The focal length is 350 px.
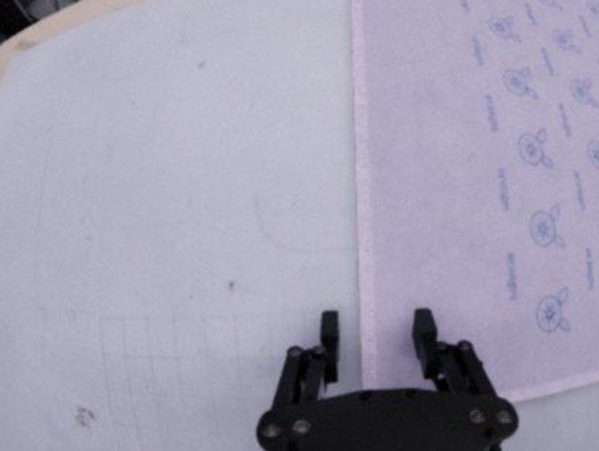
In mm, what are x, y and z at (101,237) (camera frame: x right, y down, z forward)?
(-135, 8, 212)

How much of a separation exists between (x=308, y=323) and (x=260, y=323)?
0.088 ft

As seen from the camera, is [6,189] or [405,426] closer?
[405,426]

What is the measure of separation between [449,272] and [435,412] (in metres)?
0.092

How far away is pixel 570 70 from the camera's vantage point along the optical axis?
18.7cm

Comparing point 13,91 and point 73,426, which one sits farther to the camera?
point 13,91

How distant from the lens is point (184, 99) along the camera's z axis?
0.222m

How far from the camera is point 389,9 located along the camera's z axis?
0.703ft

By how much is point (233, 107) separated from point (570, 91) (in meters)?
0.240

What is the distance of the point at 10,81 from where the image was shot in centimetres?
27.0

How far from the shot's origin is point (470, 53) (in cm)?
19.9

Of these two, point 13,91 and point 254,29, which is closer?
point 254,29

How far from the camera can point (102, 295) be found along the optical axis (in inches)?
8.03

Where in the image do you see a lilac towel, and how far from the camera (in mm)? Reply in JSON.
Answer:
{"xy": [528, 225], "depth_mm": 173}

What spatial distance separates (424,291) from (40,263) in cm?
27.0

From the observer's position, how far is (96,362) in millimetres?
196

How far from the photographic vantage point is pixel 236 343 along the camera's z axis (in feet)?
0.614

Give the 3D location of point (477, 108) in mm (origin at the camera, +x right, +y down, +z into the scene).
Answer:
(110, -75, 191)
